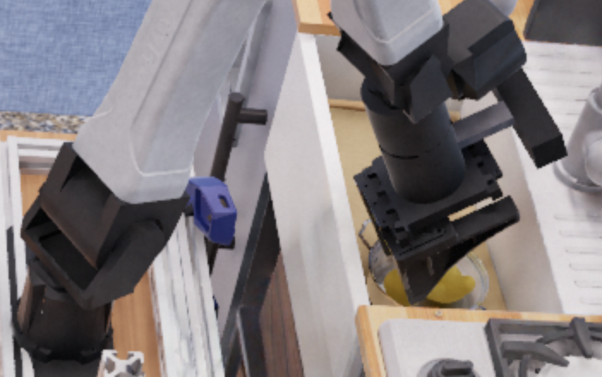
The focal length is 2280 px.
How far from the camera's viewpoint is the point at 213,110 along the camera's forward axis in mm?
2270

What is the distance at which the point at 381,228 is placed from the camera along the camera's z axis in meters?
1.72

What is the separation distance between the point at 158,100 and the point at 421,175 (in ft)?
1.02

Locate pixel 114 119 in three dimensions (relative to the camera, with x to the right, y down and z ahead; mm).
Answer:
(-119, -44, 1458)

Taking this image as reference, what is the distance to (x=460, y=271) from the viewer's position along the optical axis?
1841 mm

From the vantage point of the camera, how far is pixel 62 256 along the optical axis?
5.001 feet

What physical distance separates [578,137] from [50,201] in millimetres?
485

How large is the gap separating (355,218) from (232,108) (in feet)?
0.65

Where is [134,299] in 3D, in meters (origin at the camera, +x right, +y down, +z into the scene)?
(-0.118, 0.079, 1.629)

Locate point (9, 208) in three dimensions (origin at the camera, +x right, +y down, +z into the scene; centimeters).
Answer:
(-21.0, 1.4, 165.1)

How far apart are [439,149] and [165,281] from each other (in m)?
0.22

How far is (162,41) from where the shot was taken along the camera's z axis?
142.2 centimetres

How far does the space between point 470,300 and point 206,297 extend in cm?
29.3

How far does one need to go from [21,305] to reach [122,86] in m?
0.19

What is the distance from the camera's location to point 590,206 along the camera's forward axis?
1803mm

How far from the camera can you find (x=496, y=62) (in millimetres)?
1659

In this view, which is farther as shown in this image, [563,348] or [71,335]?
[563,348]

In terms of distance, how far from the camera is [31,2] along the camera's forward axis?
7.846ft

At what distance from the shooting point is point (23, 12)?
240.0 cm
